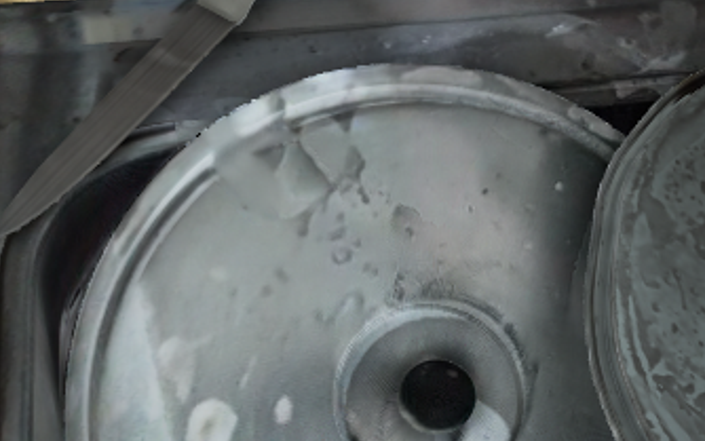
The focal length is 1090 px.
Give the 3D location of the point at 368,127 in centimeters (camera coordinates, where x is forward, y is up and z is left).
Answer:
(50.7, 4.3, -0.7)

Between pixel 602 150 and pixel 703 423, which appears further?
pixel 602 150

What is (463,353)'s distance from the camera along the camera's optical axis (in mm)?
485

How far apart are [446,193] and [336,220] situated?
0.052 metres

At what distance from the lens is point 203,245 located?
0.487m

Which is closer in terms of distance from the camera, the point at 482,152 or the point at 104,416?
the point at 104,416

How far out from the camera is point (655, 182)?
488mm

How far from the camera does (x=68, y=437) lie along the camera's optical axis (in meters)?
0.460

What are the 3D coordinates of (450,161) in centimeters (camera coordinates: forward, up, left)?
(50.5, 2.7, -4.5)

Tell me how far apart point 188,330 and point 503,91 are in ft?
0.598

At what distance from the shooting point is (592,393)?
1.590 feet

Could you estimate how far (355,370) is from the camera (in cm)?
47.9

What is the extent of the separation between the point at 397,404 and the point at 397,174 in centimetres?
10.4

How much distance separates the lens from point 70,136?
488 mm

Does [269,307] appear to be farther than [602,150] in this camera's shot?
No

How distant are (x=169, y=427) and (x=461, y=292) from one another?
0.458 feet

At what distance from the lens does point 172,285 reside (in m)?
0.482
